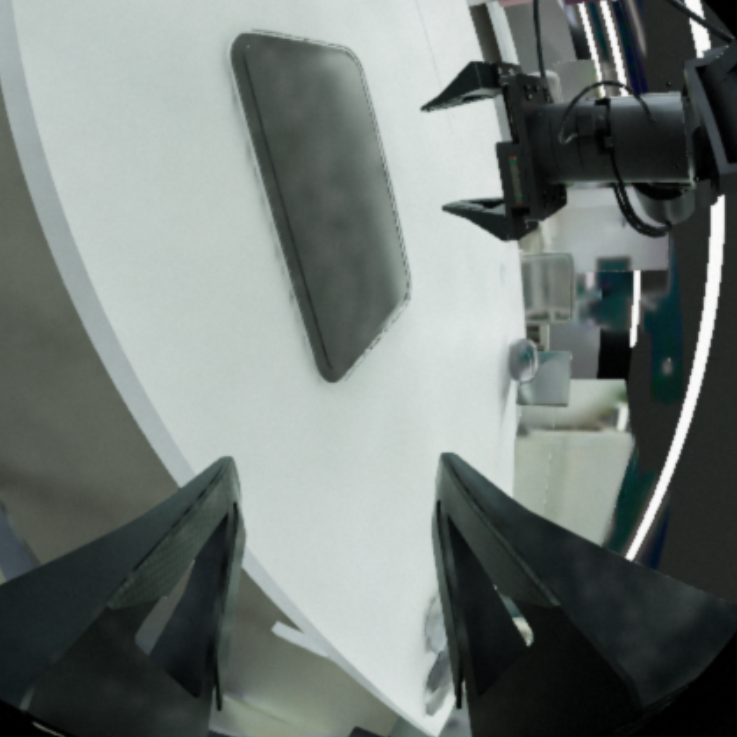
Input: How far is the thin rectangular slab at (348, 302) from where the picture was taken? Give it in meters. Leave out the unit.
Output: 0.279
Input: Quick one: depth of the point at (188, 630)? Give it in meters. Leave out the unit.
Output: 0.072
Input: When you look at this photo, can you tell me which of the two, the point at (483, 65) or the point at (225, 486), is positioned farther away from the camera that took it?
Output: point at (483, 65)
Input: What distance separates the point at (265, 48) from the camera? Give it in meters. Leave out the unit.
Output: 0.178
